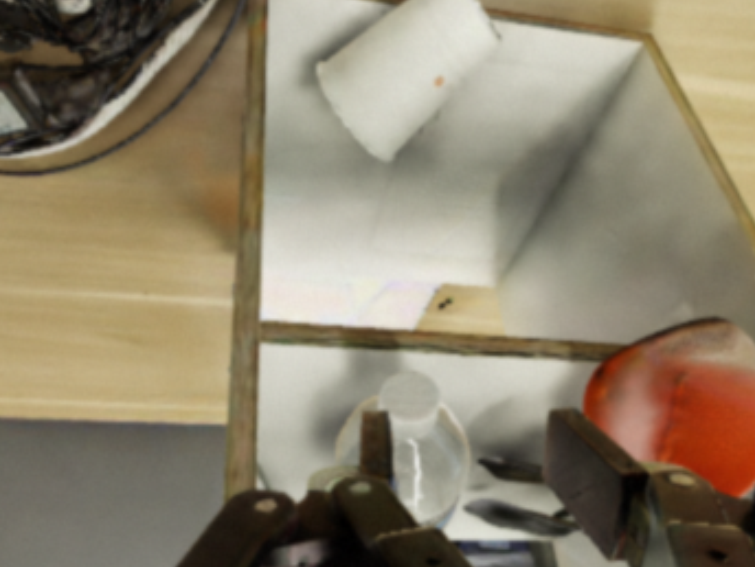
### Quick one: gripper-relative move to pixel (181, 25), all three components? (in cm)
14.8 centimeters left, 15.4 centimeters up and 36.0 centimeters forward to reach pixel (181, 25).

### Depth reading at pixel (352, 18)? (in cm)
44.6 centimeters or so.

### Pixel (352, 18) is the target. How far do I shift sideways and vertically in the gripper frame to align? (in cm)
To line the gripper up with pixel (352, 18) in its own frame, it should move 2.3 centimeters left and 15.8 centimeters up.

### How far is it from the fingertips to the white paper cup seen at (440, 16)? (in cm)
33.8 centimeters, roughly.

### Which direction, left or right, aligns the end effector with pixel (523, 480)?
Right.

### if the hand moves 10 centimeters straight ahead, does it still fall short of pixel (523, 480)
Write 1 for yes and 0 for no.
1

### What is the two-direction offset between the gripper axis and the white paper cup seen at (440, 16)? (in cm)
The sideways and vertical offset from the gripper's axis to the white paper cup seen at (440, 16) is 3.2 centimeters right and 15.0 centimeters up.

